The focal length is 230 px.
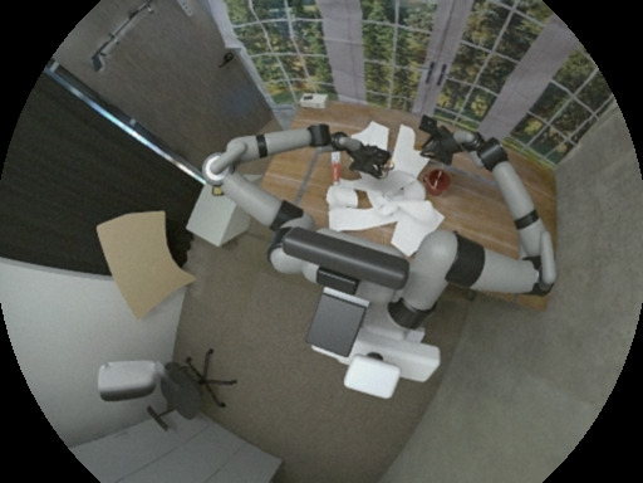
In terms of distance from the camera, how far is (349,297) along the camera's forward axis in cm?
52.1

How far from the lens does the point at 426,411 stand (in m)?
1.333

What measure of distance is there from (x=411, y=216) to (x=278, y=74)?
960mm

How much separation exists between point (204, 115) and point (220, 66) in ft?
1.500

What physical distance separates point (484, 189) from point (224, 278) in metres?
2.067

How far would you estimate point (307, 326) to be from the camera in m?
1.701

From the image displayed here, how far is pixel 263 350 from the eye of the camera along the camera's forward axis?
173.5cm

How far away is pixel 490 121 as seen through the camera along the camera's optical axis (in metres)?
0.716

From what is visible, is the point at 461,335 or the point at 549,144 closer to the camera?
the point at 549,144

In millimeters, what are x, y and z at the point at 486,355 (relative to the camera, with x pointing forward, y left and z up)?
(973, -989, -681)

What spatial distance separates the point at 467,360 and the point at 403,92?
5.377 ft

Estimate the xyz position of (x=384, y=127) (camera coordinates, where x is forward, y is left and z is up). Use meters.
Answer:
(0.917, -0.291, 0.522)

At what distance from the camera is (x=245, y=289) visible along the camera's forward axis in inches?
73.79

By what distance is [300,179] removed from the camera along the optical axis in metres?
0.981

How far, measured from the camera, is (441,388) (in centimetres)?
132.2

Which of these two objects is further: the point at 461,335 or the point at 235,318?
the point at 235,318

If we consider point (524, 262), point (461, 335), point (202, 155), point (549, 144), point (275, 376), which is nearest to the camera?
point (524, 262)
